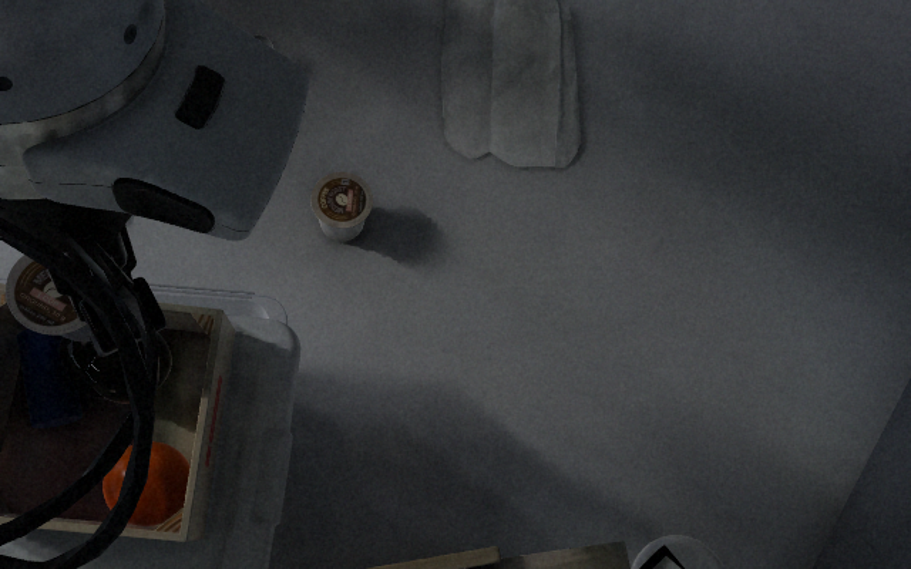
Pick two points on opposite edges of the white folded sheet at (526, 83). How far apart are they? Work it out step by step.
Physical size: about 13.0 cm
Edge pixels: (441, 83), (577, 83)
Size in pixels = 577 - 441 = 136 px
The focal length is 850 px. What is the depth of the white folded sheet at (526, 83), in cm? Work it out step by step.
Distance from the camera = focal length * physical size / size in pixels = 850 * 13.0 / 136 = 81.2 cm
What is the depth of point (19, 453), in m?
0.520
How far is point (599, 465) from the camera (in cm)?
69.1
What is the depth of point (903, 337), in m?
0.765
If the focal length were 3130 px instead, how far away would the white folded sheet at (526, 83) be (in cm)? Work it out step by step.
Distance from the camera = focal length * physical size / size in pixels = 3130 * 13.0 / 136 = 299.2 cm
